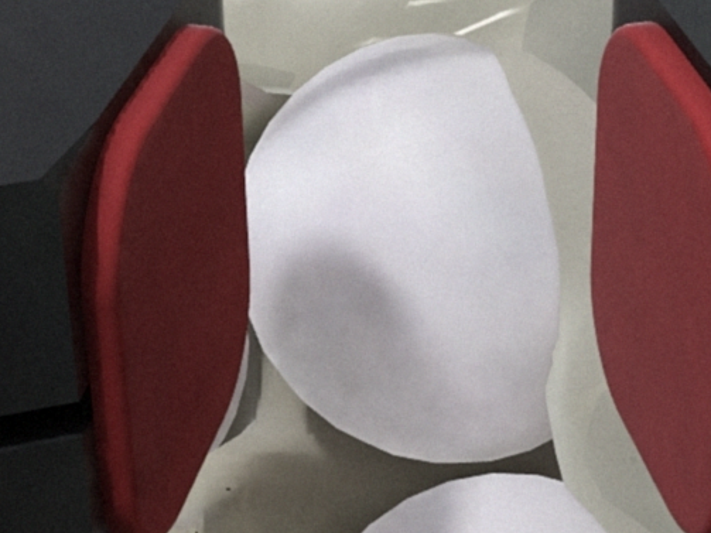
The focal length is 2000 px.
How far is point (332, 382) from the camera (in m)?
0.205
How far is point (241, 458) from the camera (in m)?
0.215
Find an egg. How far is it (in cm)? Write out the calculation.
Pixel: (423, 209)
Edge pixels: (398, 37), (408, 457)
Size in the image = √((408 − 398)² + (457 − 37)²) = 420 px
True size ≈ 4.4 cm
Depth = focal length × true size / size in the image = 2000 × 4.4 / 420 = 21.0 cm
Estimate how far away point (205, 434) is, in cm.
15.4
